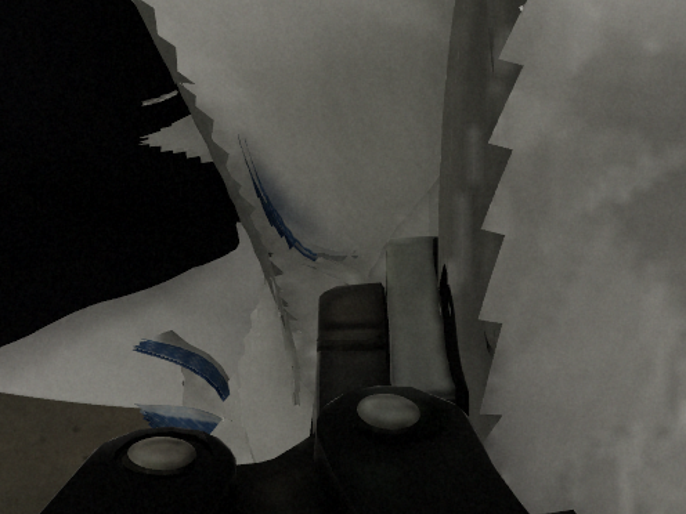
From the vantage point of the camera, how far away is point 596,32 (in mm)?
128

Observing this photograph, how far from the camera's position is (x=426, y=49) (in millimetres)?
198

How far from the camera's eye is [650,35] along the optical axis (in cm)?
12.8

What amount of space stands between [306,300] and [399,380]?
0.404 feet

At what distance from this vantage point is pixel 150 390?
52.0 centimetres

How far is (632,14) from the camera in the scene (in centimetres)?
12.8

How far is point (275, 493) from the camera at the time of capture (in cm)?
12.0

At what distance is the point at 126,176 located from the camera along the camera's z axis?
39.9 cm

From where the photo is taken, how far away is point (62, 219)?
18.54 inches

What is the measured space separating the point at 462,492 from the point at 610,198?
3.4 centimetres

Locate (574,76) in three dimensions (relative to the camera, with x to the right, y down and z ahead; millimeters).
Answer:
(20, -15, 130)

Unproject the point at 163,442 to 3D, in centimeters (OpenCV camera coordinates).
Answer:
(-1.4, 1.4, 11.6)

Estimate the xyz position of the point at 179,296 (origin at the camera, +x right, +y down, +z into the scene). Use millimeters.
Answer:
(-55, 13, 505)

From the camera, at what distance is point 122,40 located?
39.2cm
